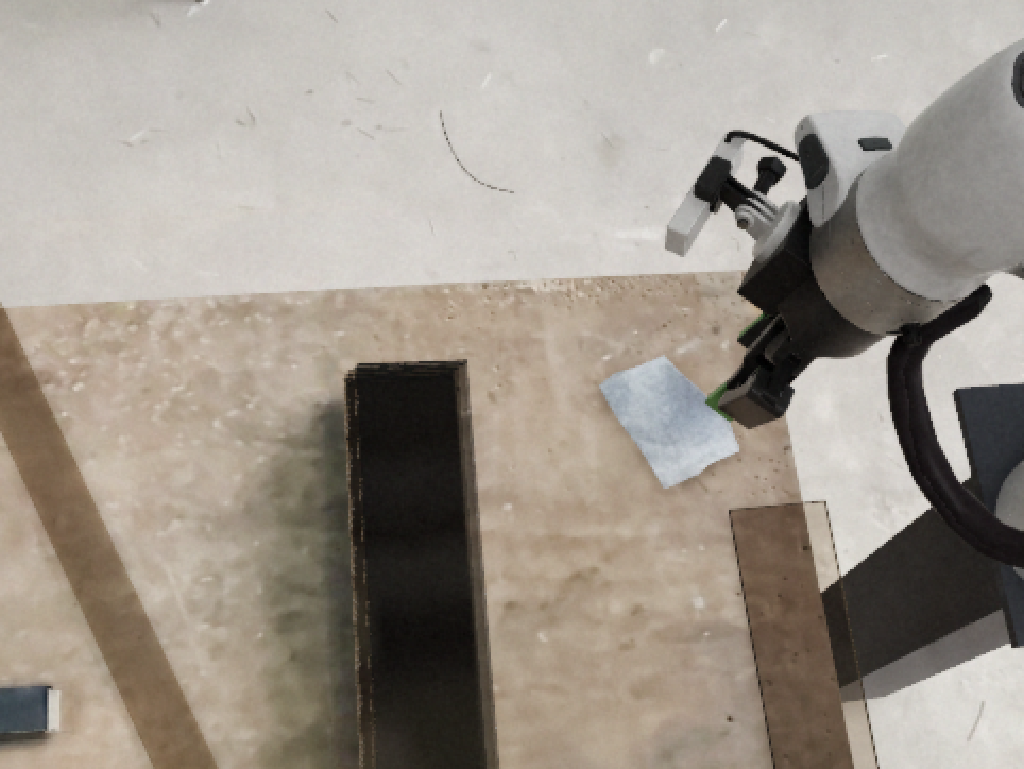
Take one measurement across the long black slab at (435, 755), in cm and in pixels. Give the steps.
True size ≈ 8.8 cm
Edge pixels: (376, 758), (498, 752)
Apparent size = √((498 - 376)² + (758 - 752)²) = 122 px
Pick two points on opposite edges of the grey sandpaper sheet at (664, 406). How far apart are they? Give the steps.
True size ≈ 10.8 cm
Edge pixels: (637, 366), (705, 467)
Apparent size = √((705 - 637)² + (467 - 366)²) = 122 px
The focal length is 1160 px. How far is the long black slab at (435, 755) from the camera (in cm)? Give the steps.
Depth = focal length · true size / apparent size = 1160 · 8.8 / 122 = 83.7 cm
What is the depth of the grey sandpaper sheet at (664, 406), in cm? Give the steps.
Depth = focal length · true size / apparent size = 1160 · 10.8 / 122 = 102.7 cm
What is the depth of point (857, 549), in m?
1.86
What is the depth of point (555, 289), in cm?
103.4
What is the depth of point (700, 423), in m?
1.01
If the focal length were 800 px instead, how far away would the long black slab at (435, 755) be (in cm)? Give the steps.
Depth = focal length · true size / apparent size = 800 · 8.8 / 122 = 57.7 cm
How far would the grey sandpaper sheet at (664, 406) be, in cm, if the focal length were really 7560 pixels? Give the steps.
Depth = focal length · true size / apparent size = 7560 · 10.8 / 122 = 669.2 cm
